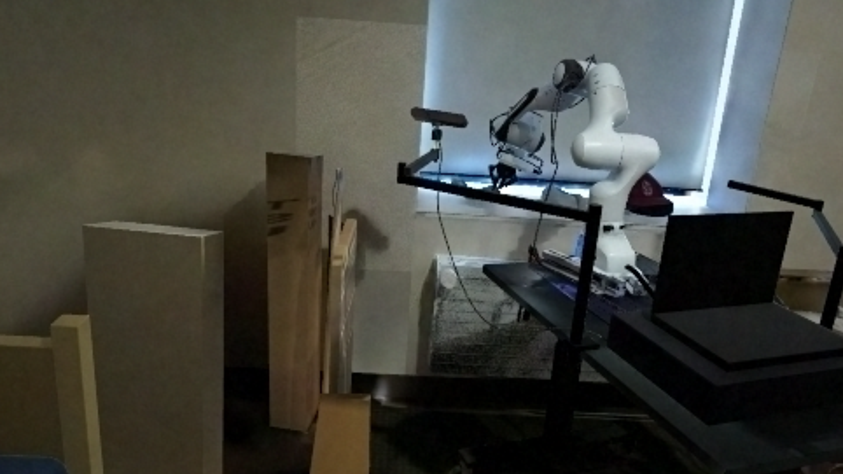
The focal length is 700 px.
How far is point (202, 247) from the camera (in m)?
1.754
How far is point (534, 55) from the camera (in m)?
2.809
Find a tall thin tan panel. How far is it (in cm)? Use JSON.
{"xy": [343, 299], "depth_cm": 225.1}
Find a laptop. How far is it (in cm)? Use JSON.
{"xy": [735, 270], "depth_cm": 165.8}
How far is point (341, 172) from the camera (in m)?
2.161
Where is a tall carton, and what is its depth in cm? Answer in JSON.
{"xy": [289, 355], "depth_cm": 246.2}
